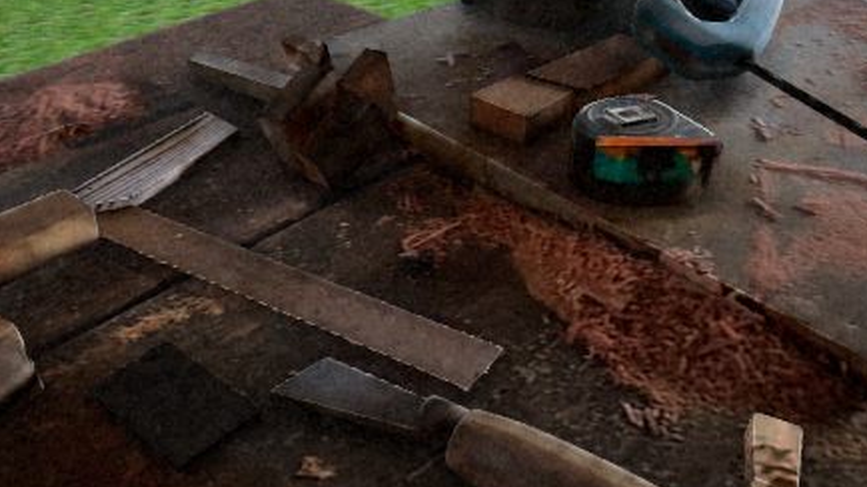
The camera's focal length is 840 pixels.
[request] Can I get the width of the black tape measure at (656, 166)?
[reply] Probably around 9.0 centimetres.
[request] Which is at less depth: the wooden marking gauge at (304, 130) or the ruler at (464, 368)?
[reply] The ruler is the nearer one.
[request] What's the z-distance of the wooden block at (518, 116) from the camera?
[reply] Looks like 57.0 centimetres.
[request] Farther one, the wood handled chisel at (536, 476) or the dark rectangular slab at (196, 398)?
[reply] The dark rectangular slab is further.
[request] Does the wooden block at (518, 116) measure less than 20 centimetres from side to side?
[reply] yes
